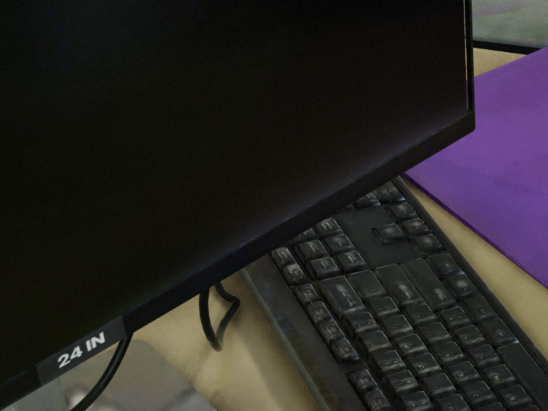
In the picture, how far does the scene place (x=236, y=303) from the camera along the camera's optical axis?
38.21 inches

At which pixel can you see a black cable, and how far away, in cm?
[118, 351], 75.1 cm

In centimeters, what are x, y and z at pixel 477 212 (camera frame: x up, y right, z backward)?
(-0.5, 14.1, -103.6)

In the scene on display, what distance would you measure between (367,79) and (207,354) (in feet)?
0.863

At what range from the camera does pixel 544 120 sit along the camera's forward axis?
1113mm

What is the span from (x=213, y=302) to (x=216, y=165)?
0.952ft

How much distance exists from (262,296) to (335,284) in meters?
0.047

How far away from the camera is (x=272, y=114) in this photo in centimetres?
71.6

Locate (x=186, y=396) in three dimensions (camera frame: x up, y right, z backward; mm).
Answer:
(-115, -53, -903)

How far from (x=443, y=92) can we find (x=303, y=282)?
20.5 centimetres

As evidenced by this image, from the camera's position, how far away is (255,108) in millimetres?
707

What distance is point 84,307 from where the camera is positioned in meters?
0.684

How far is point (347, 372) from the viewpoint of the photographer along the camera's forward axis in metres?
0.887

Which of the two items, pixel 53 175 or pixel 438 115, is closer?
pixel 53 175

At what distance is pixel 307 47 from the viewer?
28.15 inches

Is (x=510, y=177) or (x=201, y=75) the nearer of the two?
(x=201, y=75)

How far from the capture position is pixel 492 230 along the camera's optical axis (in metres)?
1.021

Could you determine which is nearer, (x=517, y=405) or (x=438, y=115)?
(x=438, y=115)
